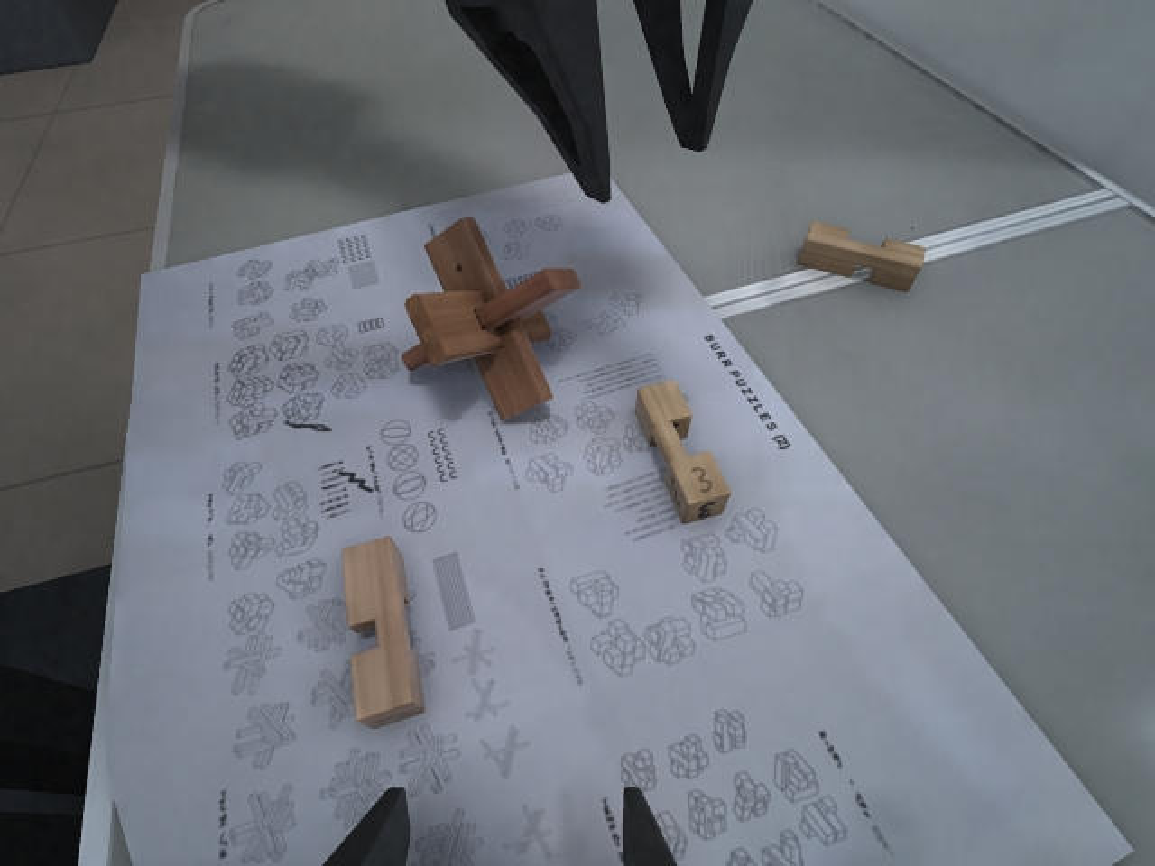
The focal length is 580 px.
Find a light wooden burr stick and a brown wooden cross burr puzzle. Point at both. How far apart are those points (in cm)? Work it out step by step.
Light wooden burr stick: at (381, 594), depth ≈ 20.6 cm
Brown wooden cross burr puzzle: at (506, 304), depth ≈ 24.1 cm
Offset across the image ≈ 11.9 cm
Depth offset = 24.1 - 20.6 = 3.5 cm
Total distance = √(offset across the image² + depth offset²) = √(11.9² + 3.5²) = 12.4 cm
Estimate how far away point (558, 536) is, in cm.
23.8
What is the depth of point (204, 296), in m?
0.328
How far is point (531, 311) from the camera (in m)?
0.256
